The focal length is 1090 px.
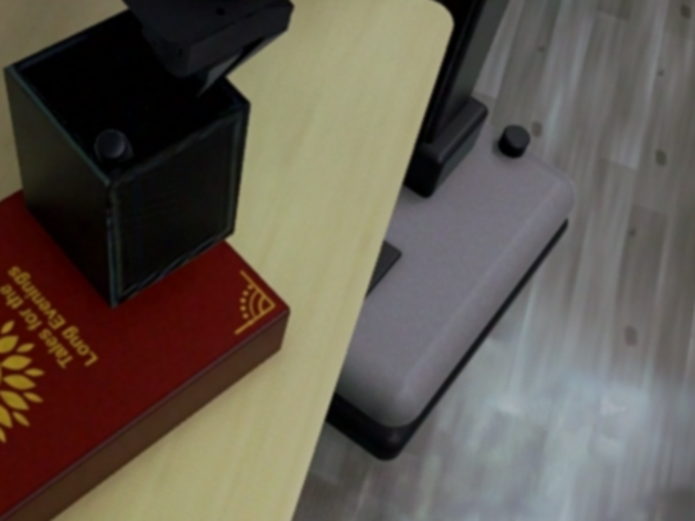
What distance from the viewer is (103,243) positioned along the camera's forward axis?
579mm

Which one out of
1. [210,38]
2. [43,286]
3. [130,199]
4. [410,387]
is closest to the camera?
[210,38]

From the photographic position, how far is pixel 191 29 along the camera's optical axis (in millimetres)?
490

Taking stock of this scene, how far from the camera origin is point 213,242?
0.659 meters

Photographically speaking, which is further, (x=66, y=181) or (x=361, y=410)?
(x=361, y=410)

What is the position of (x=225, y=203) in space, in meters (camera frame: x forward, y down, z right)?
(0.633, -0.032, -0.070)

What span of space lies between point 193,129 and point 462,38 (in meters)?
0.748

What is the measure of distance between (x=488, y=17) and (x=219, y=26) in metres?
0.803

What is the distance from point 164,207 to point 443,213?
905 millimetres

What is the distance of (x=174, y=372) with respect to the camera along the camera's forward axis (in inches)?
25.44

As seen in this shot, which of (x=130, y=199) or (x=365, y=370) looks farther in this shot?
(x=365, y=370)

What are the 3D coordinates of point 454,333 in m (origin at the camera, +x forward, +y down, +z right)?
(1.370, 0.092, 0.135)

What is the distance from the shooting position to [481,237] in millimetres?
1450

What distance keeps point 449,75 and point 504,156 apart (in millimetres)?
259

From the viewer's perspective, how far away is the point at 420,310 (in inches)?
54.10

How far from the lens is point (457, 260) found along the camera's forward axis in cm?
142.4

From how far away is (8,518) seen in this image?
1.926 ft

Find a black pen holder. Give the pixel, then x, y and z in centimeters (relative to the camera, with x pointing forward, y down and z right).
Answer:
(167, 185), at (57.1, -3.9, -9.3)
